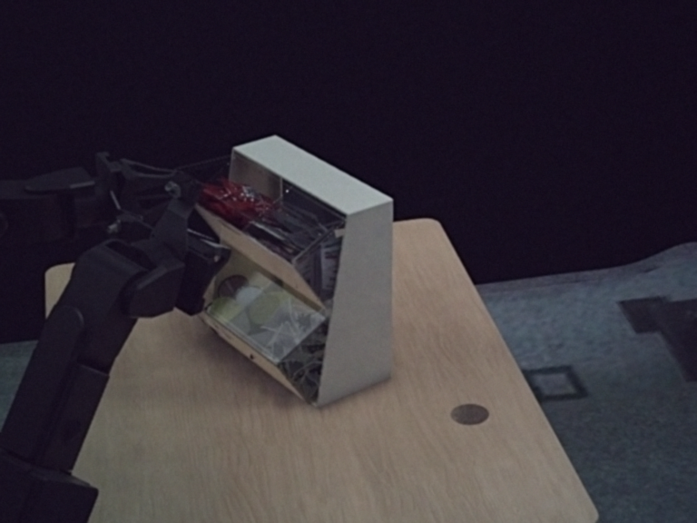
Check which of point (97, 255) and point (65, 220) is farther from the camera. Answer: Point (65, 220), by depth.
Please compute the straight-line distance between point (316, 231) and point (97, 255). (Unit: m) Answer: ~0.47 m
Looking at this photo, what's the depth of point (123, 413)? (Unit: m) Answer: It's about 1.92 m away.
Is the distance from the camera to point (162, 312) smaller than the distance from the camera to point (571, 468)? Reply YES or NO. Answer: YES.
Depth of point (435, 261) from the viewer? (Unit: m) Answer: It's roughly 2.24 m from the lens.
